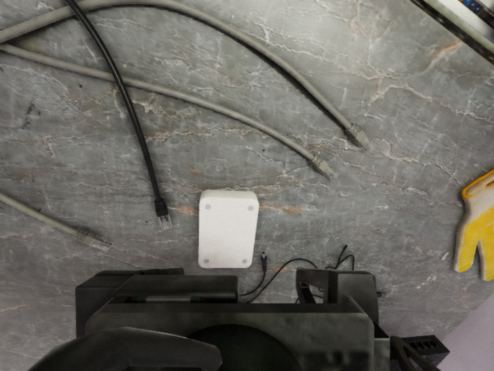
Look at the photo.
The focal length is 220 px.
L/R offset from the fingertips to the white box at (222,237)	left: 2.4 centimetres
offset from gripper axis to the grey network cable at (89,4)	left: 12.6 centimetres / up: 22.6 centimetres
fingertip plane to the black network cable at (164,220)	8.2 centimetres
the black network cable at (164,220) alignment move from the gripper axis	left: 9.2 centimetres / up: 3.1 centimetres
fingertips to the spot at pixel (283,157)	right: 5.0 centimetres / up: 10.6 centimetres / forward: 8.4 centimetres
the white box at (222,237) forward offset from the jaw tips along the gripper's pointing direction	8.9 centimetres
